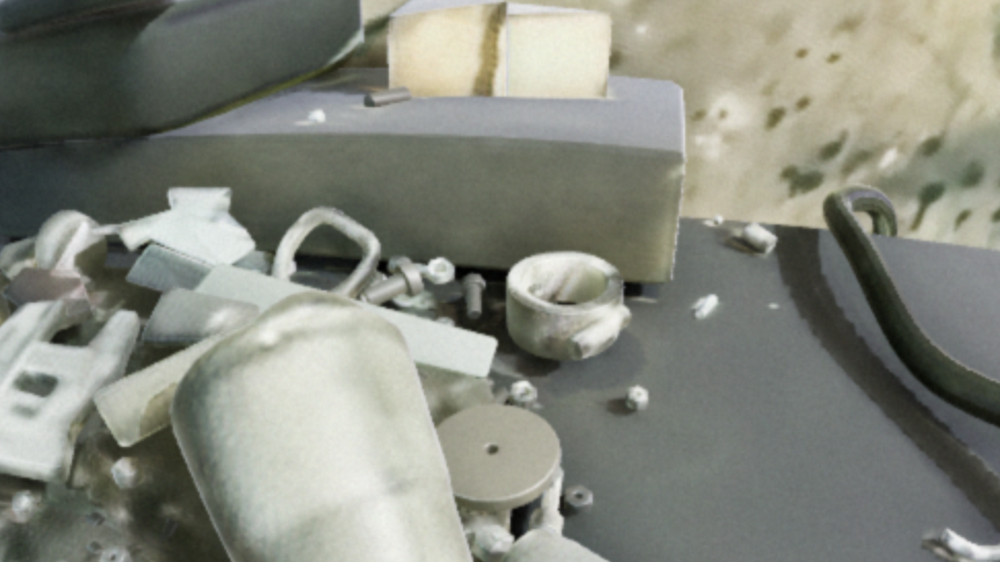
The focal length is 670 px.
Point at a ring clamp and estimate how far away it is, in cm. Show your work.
Pixel: (591, 313)
Edge pixels: (506, 305), (623, 305)
Apparent size = 623 - 506 = 117 px
Physical size: about 2.5 cm
Depth = focal length * physical size / apparent size = 670 * 2.5 / 117 = 14.3 cm
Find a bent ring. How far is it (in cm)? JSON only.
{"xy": [322, 217], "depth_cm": 13.8}
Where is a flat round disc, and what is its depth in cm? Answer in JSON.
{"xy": [492, 449], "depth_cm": 10.8}
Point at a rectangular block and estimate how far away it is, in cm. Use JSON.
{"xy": [435, 33], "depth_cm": 17.6}
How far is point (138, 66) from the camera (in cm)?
13.7
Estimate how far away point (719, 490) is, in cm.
11.9
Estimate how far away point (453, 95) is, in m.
0.186
